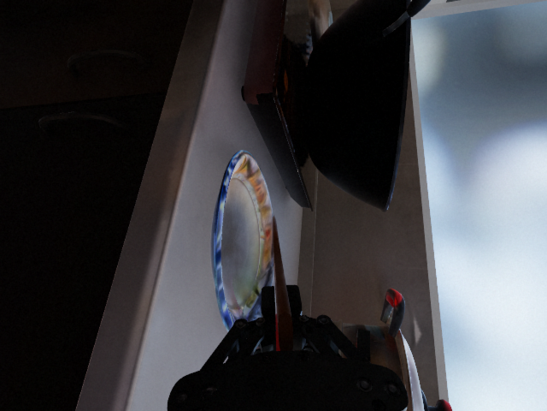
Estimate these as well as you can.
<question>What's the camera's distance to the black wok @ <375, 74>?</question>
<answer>~0.307 m</answer>
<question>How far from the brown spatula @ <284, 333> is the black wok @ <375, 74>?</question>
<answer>~0.294 m</answer>
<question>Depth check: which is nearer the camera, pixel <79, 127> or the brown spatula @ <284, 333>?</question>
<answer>the brown spatula @ <284, 333></answer>
